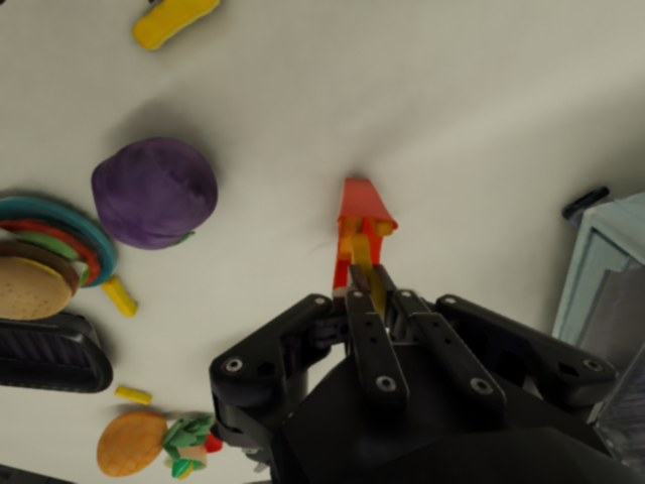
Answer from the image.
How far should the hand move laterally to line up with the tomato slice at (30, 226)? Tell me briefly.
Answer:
24.9 cm left or so.
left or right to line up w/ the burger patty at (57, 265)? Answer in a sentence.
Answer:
I'm going with left.
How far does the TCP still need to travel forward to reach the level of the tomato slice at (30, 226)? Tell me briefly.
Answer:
Approx. 5.5 cm.
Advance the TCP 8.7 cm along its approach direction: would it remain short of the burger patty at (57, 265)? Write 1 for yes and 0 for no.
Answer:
0
